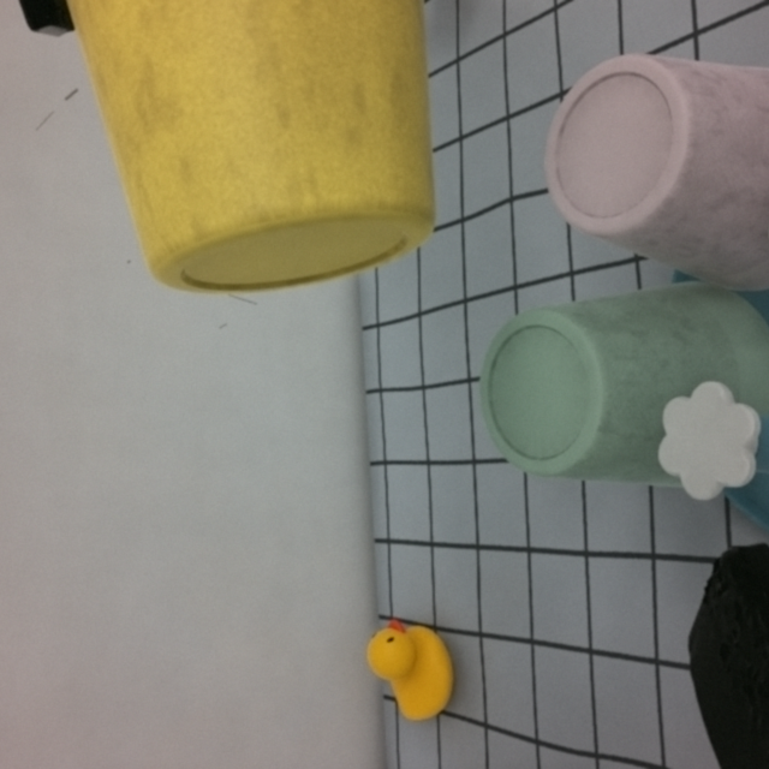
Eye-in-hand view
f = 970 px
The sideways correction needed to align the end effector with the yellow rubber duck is 36 mm to the right.
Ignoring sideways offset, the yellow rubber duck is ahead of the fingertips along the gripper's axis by 228 mm.
